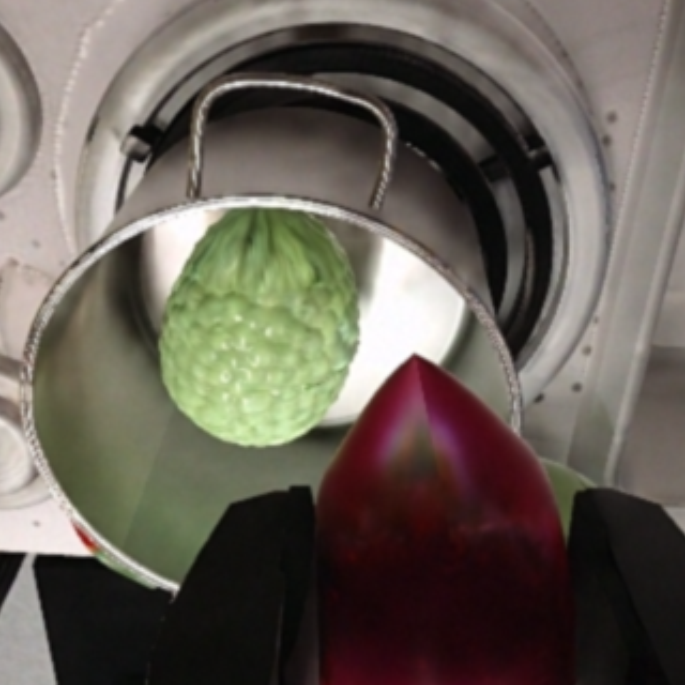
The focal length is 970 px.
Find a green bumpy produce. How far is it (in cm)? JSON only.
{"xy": [255, 305], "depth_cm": 18.9}
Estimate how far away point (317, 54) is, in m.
0.206
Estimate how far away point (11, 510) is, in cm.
29.8
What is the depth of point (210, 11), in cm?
20.8
